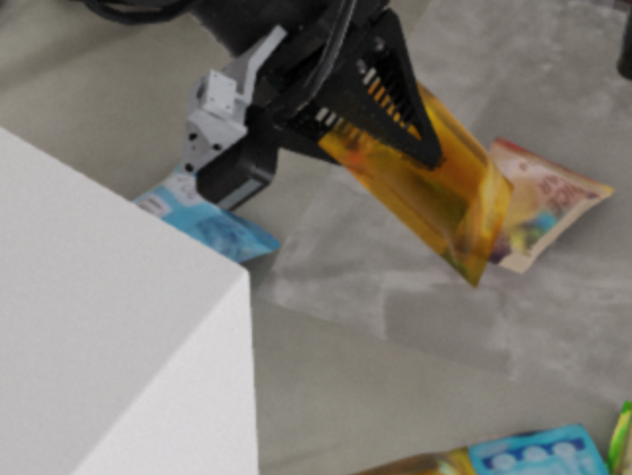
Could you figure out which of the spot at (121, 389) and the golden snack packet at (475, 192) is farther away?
The golden snack packet at (475, 192) lies farther out.
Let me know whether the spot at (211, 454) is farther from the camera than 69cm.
Yes
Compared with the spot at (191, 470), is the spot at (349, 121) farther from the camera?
Yes
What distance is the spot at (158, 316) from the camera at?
Close to 94.6cm.
